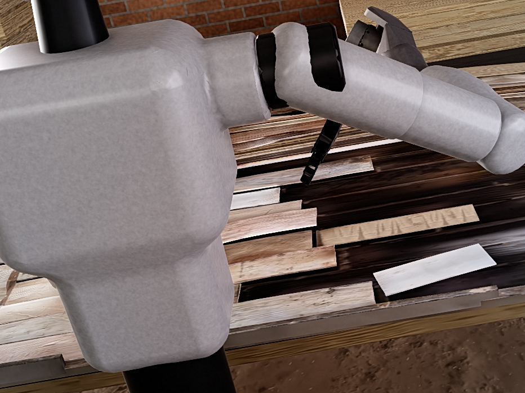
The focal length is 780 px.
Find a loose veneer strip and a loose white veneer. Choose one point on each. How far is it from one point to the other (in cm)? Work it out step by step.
Loose veneer strip: pixel (388, 227), depth: about 141.1 cm
Loose white veneer: pixel (448, 264), depth: about 126.5 cm
Gap in the image plane: about 10.9 cm
Depth gap = 141.1 - 126.5 = 14.6 cm
Distance = sqrt(gap in the image plane^2 + depth gap^2) = sqrt(10.9^2 + 14.6^2) = 18.2 cm
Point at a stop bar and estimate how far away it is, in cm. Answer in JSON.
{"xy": [24, 368], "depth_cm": 115.6}
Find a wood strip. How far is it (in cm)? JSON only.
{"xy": [263, 224], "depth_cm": 147.0}
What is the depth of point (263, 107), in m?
0.834
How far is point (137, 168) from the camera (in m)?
0.782
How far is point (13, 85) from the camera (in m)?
0.752
